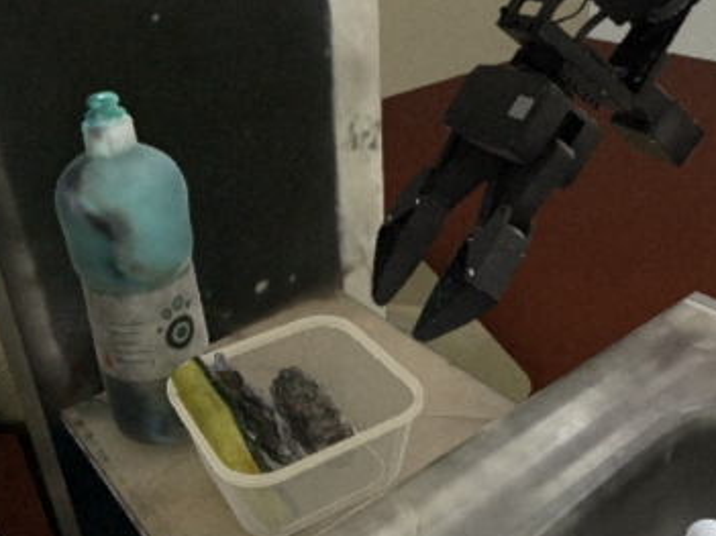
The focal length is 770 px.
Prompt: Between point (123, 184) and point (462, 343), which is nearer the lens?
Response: point (123, 184)

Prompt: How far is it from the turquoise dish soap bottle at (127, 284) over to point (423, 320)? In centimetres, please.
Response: 19.4

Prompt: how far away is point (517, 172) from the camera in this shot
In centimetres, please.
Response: 46.6

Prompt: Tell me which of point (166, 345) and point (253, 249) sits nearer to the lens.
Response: point (166, 345)

